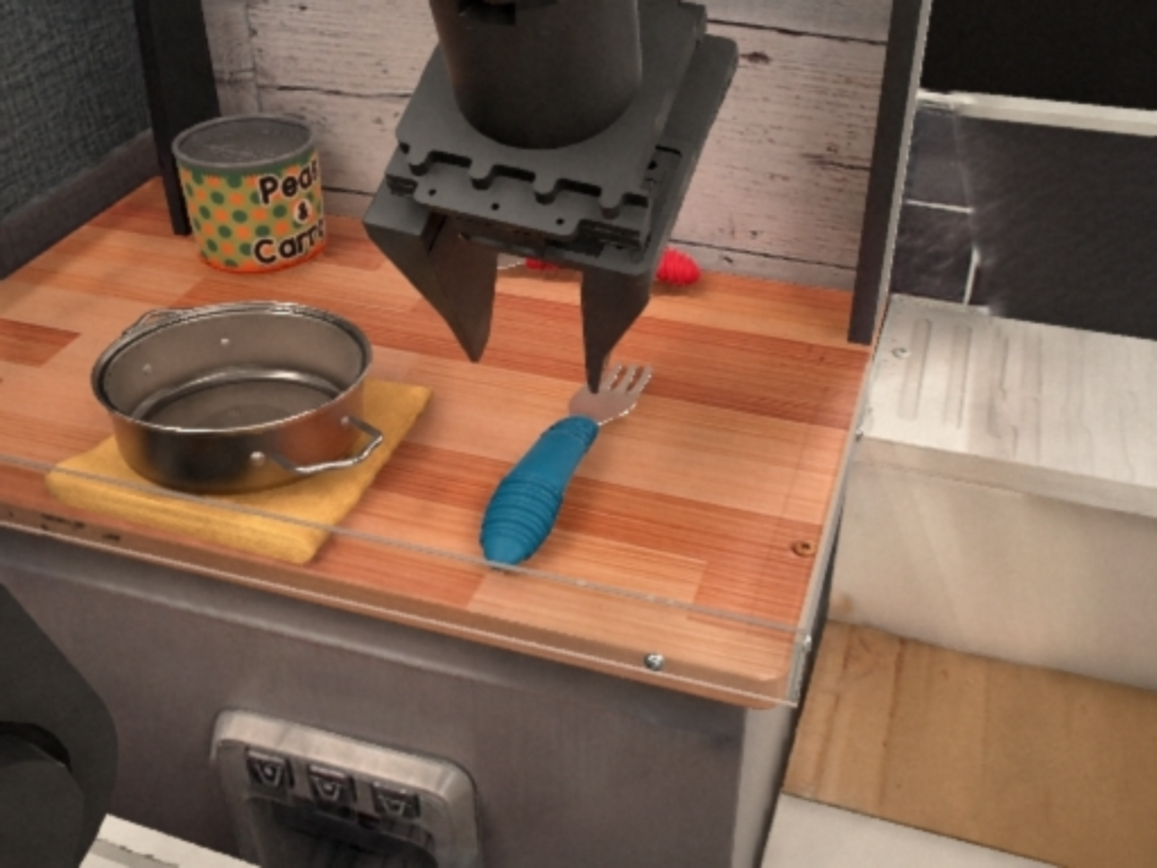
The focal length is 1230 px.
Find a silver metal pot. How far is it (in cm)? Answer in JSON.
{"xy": [215, 378], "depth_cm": 50.7}
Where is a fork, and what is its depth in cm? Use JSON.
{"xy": [552, 469], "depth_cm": 44.0}
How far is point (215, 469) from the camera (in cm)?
42.8
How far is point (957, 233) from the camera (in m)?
0.673
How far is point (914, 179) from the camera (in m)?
0.665
